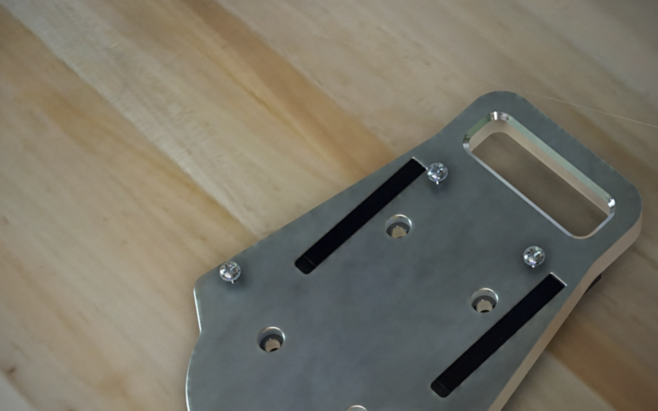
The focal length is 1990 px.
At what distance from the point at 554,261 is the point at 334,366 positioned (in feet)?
0.45

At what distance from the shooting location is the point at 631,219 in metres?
1.13

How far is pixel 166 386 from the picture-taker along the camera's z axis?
1.14 m

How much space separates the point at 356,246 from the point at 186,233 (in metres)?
0.11

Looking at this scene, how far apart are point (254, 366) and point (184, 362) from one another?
0.05m

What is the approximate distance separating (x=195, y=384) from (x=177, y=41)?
262 millimetres

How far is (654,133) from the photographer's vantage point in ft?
3.98

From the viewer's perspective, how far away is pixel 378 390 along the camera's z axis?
3.587 feet

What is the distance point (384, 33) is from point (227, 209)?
0.16 m

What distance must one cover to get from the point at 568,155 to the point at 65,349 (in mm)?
311

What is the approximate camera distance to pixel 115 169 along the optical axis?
1.22 metres

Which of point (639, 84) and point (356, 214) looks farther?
point (639, 84)

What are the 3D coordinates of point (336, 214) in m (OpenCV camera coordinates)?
(0.004, 0.005, 1.152)

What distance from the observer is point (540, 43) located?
4.115ft

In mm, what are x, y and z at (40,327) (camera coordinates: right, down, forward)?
(-168, 71, 1162)

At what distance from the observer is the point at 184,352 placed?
1147 mm

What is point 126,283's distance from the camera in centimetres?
117.5

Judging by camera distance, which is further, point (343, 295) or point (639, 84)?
point (639, 84)

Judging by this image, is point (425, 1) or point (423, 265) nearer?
point (423, 265)

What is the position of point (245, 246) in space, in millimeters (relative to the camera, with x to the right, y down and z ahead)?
(-49, 25, 1184)

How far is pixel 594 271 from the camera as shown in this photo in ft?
3.69
